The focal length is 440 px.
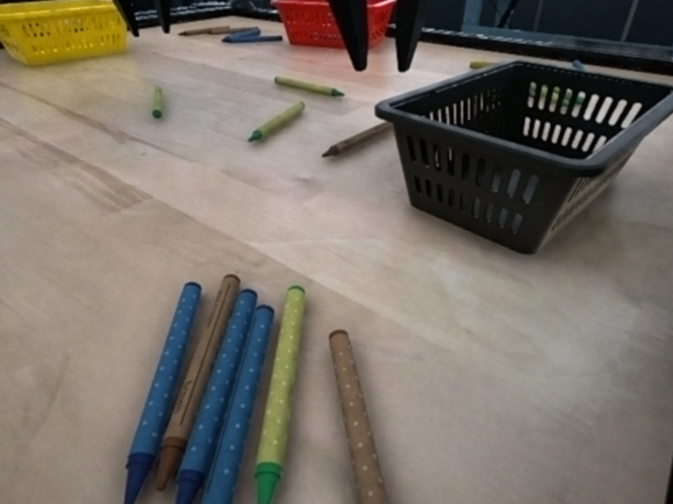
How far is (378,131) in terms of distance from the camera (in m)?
0.342

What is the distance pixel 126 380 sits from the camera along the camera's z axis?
0.158 metres

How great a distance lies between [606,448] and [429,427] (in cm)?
5.4

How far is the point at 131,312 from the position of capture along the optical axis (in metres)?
0.187

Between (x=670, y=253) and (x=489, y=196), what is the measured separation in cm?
9.8

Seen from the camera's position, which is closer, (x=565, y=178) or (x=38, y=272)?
(x=565, y=178)

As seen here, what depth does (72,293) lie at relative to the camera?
0.648ft

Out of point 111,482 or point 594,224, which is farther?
point 594,224

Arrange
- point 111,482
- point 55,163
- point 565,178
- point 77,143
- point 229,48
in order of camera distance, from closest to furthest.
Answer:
1. point 111,482
2. point 565,178
3. point 55,163
4. point 77,143
5. point 229,48

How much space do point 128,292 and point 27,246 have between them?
2.96 inches

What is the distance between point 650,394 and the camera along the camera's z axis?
0.486 feet

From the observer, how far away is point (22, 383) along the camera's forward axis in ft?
0.517

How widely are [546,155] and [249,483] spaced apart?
0.158 m

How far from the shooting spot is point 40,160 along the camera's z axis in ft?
1.039

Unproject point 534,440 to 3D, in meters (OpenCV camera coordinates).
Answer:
(0.062, 0.060, 0.135)

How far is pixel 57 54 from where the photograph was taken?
564 millimetres

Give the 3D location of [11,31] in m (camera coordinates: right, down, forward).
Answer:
(-0.380, -0.257, 0.522)
